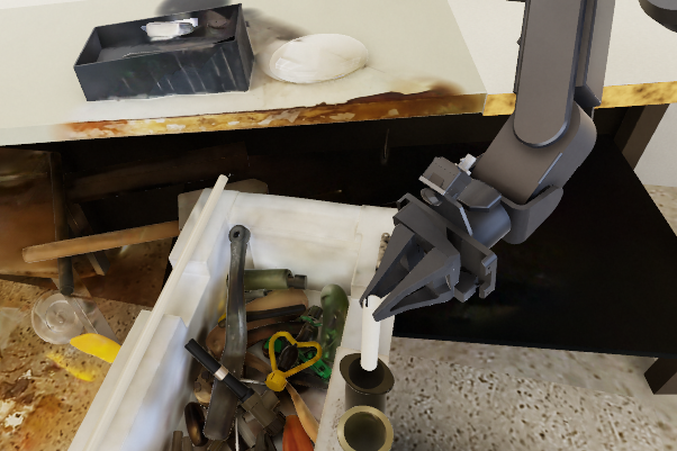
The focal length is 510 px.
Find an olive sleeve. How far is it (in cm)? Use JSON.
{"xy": [361, 444], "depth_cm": 55.7}
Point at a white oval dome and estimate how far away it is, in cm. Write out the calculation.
Position in the image: (334, 63)
Endpoints: (271, 58), (367, 58)
Size in pixels = 367 - 271 = 96 px
True size ~ 13.2 cm
Depth = focal length * true size / size in pixels = 510 * 13.2 / 96 = 70.1 cm
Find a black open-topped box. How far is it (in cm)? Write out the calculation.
Position in the image: (196, 48)
Endpoints: (75, 73), (251, 46)
Size in pixels = sqrt((251 - 75)**2 + (73 - 46)**2) = 178 px
True size ~ 24.9 cm
Depth = focal length * true size / size in pixels = 510 * 24.9 / 178 = 71.3 cm
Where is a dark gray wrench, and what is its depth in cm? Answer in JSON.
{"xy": [234, 341], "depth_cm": 79.8}
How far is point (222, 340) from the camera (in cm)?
84.1
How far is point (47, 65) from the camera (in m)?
0.805
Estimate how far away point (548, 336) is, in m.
1.007
